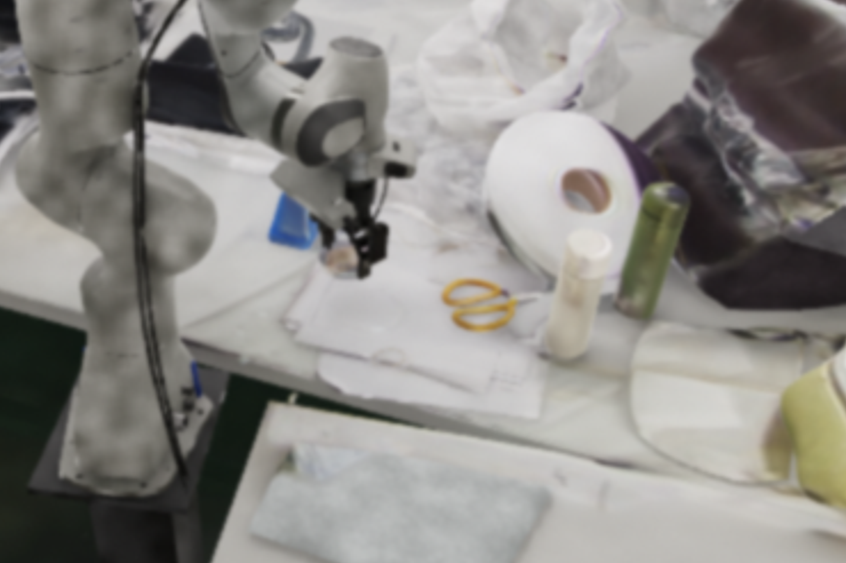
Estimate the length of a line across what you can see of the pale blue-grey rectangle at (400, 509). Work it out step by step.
True size ~ 30.9 cm
Edges: (279, 466), (518, 551)
Size in pixels = sqrt((518 - 279)**2 + (551 - 466)**2) = 254 px
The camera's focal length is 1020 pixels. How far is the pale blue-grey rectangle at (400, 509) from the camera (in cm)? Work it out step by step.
Distance from the camera = focal length * true size / size in pixels = 1020 * 30.9 / 254 = 124.1 cm
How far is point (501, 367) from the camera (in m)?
1.437
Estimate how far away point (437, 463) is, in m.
1.293
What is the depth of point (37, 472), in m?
1.262
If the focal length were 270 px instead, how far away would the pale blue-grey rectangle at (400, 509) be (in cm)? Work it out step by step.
Distance from the camera = focal length * true size / size in pixels = 270 * 30.9 / 254 = 32.8 cm
